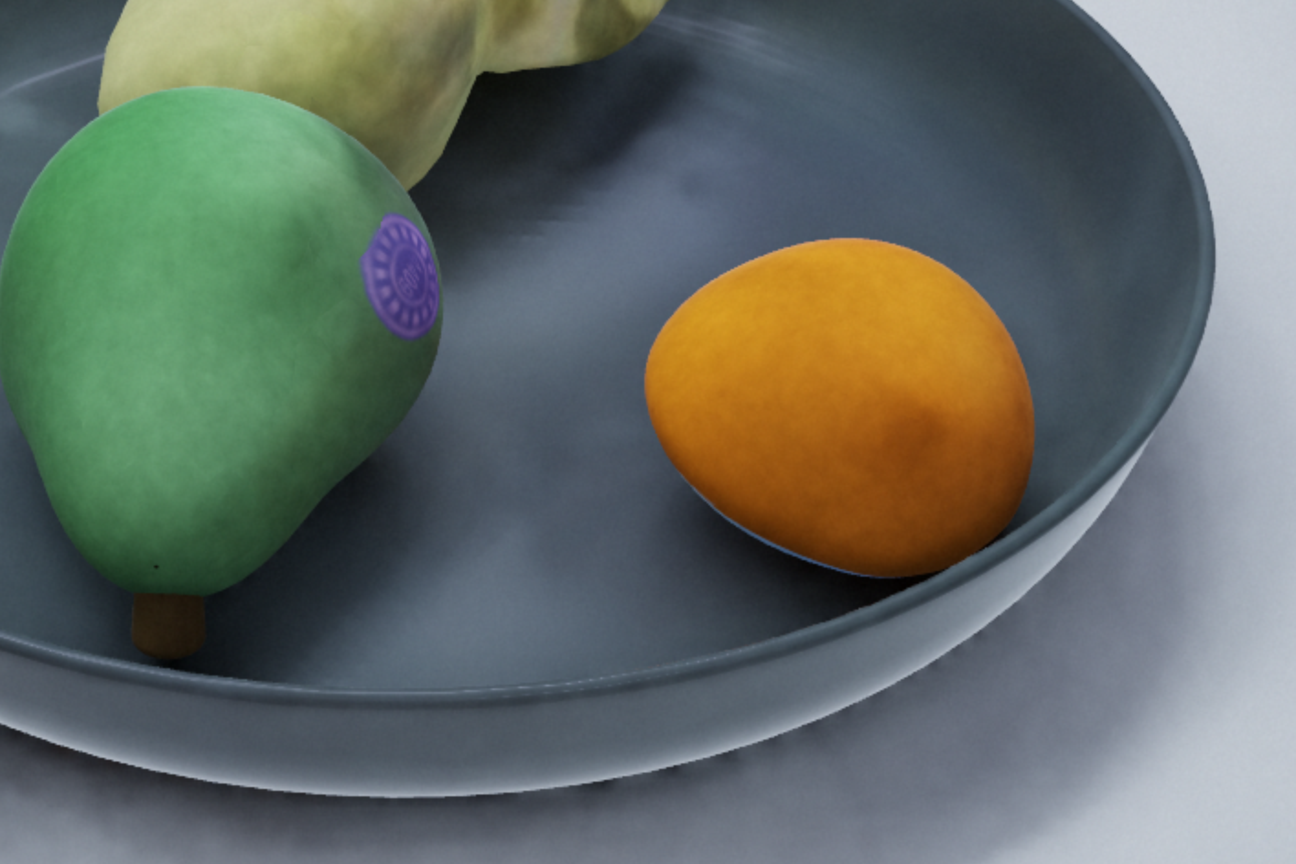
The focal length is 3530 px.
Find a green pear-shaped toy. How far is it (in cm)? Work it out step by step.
Location: (134, 383)
Opposite edges: (46, 492), (358, 142)
Size in pixels = sqrt((358 - 46)^2 + (492 - 142)^2) = 469 px
True size: about 7.1 cm
Distance from the camera = focal length * true size / size in pixels = 3530 * 7.1 / 469 = 53.4 cm
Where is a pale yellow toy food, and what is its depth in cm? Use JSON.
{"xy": [315, 19], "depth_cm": 56.0}
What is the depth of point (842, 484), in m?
0.498
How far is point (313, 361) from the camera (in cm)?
50.4
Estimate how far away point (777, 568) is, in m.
0.525
